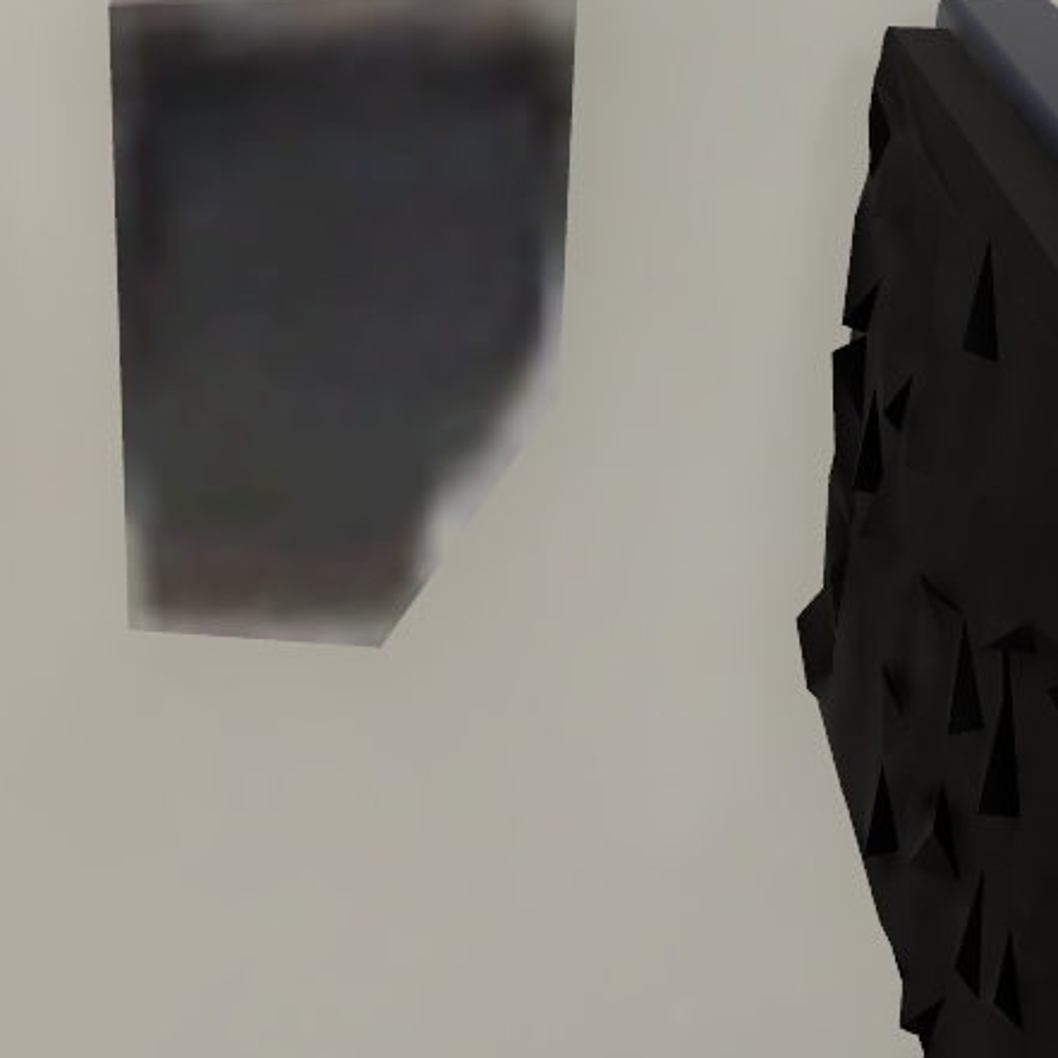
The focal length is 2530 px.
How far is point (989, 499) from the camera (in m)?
0.07
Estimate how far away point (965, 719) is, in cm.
6.9
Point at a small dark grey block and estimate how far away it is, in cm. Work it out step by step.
Pixel: (343, 140)
Edges: (117, 319), (562, 305)
Size in pixels = √((562 - 117)² + (319 - 305)²) = 445 px
Physical size ≈ 1.6 cm
Distance from the camera = focal length × physical size / size in pixels = 2530 × 1.6 / 445 = 9.1 cm
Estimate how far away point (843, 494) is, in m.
0.09
